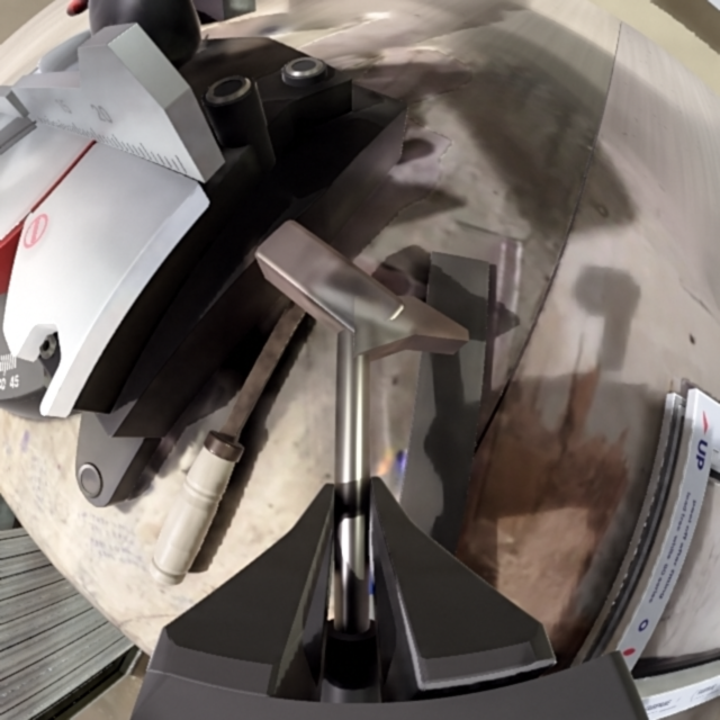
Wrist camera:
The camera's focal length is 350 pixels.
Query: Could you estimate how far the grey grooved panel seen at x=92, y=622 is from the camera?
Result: 57.5 cm
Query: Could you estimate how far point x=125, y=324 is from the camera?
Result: 11.8 cm
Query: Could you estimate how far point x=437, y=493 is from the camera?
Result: 16.1 cm
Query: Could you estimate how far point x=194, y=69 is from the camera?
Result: 14.8 cm
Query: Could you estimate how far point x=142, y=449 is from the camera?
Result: 16.0 cm
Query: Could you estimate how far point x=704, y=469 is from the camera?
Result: 14.3 cm
